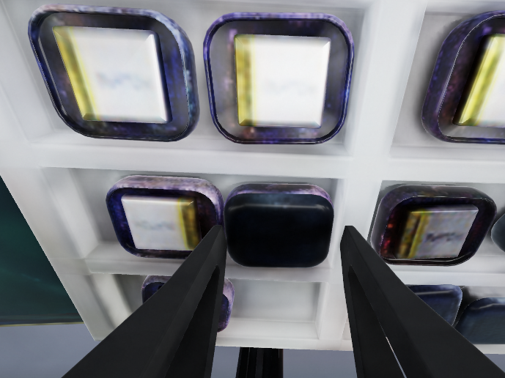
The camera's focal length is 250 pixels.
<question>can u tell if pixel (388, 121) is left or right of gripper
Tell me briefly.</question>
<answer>Right, judging by the image.</answer>
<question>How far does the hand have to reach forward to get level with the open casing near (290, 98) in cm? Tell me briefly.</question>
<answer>2 centimetres from the fingertips.</answer>
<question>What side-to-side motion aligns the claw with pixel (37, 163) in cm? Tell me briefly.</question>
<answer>9 centimetres left.</answer>
